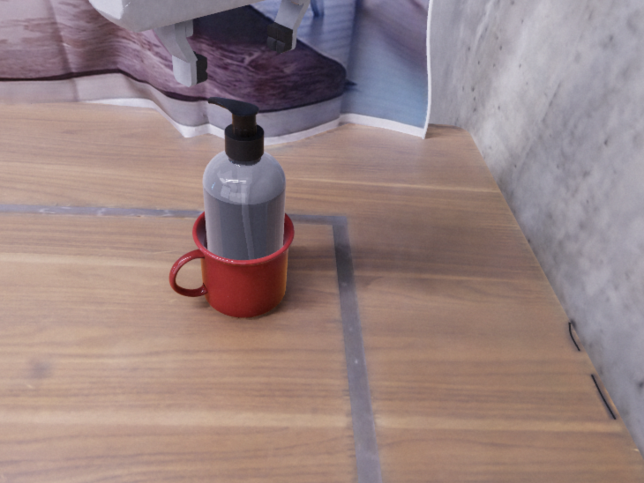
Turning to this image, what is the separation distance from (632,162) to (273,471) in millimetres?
404

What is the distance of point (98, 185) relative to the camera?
61.6 centimetres

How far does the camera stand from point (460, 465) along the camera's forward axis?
391 millimetres

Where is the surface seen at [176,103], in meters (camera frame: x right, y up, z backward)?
(-0.201, 0.191, -0.696)

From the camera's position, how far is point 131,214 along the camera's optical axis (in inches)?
22.84

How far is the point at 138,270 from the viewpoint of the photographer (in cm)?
51.5

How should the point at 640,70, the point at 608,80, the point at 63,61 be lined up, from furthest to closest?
the point at 63,61 > the point at 608,80 > the point at 640,70

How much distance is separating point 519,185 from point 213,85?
16.57 inches

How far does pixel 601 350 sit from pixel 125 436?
0.427 metres

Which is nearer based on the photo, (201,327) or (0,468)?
(0,468)

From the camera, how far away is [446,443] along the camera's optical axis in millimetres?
403

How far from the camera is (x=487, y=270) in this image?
0.564 meters

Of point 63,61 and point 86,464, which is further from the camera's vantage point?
point 63,61

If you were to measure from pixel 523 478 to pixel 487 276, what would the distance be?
22.4cm

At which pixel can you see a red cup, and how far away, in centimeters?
[263,284], 45.5 centimeters

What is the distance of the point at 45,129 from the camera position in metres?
0.701

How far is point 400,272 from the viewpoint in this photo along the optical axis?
0.548m

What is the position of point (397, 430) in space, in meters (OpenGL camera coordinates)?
(0.061, -0.154, -0.408)
